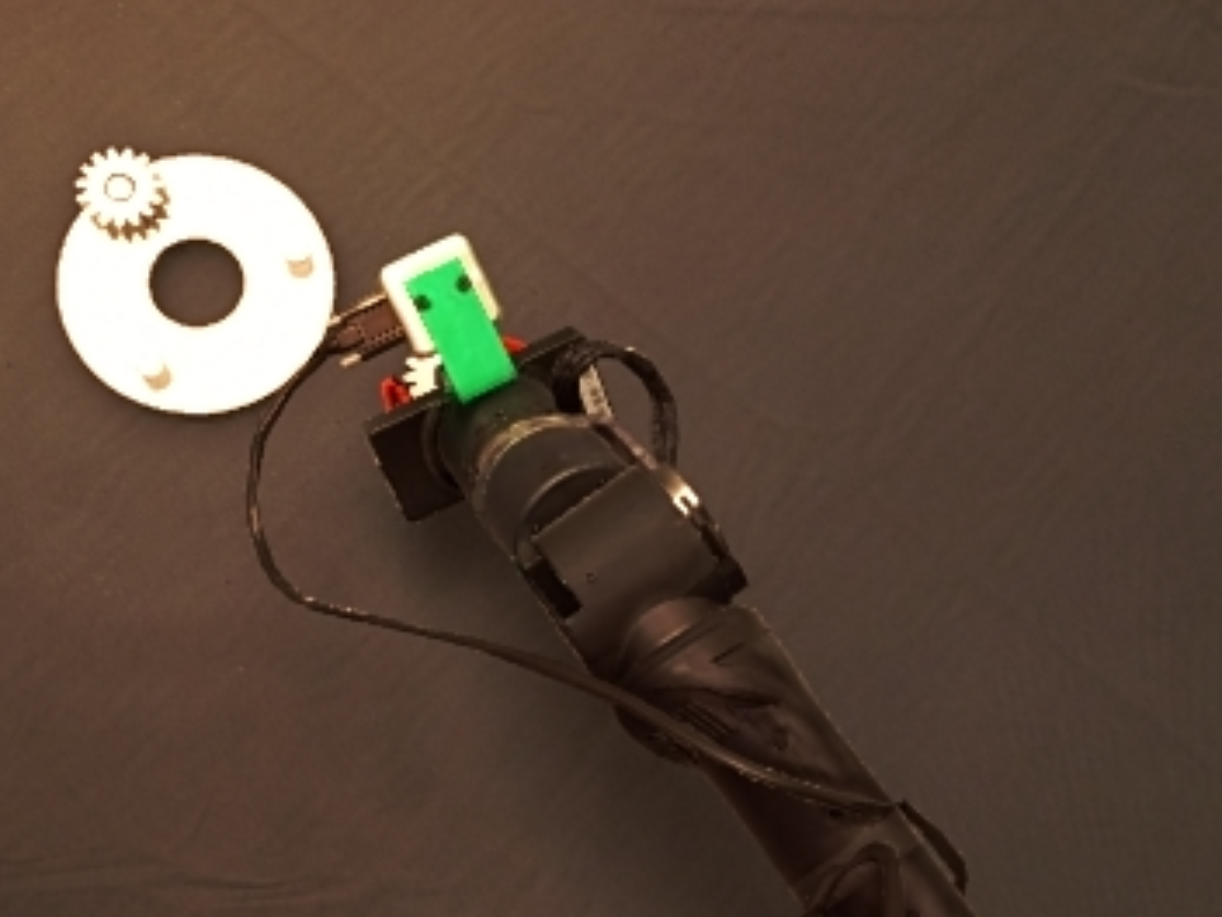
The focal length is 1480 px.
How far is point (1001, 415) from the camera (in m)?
0.839
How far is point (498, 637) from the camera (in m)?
0.777
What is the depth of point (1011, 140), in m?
0.867
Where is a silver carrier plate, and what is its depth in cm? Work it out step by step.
Pixel: (192, 383)
Edge pixels: (104, 378), (287, 195)
Span in pixels = √((287 − 104)² + (378 − 195)²) = 259 px
True span ≈ 13.5 cm
Distance = focal length × true span / span in pixels = 1480 × 13.5 / 259 = 77.1 cm
